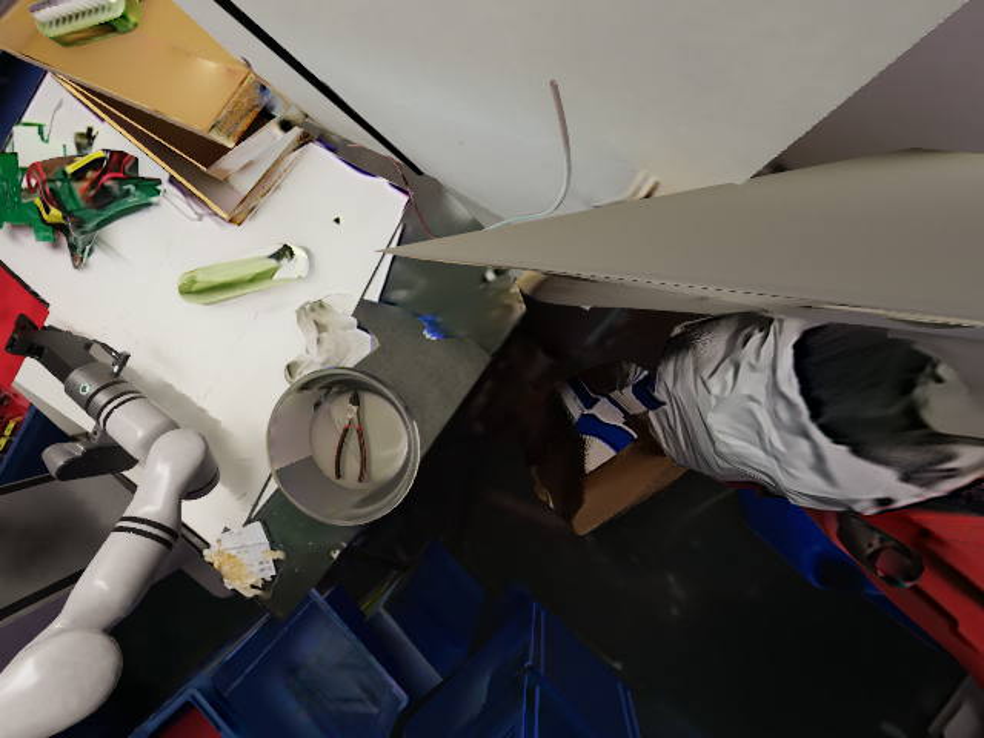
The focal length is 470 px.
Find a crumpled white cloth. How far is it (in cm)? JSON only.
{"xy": [335, 339], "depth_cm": 61.2}
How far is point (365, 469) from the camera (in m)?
0.628
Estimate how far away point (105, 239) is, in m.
0.665
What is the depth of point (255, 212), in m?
0.637
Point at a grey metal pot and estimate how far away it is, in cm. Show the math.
Location: (345, 498)
Edges: (342, 365), (342, 525)
Apparent size = 525 − 365 = 160 px
Real size ≈ 19.8 cm
Distance = focal length × real size ÷ apparent size = 470 × 19.8 ÷ 160 = 58.2 cm
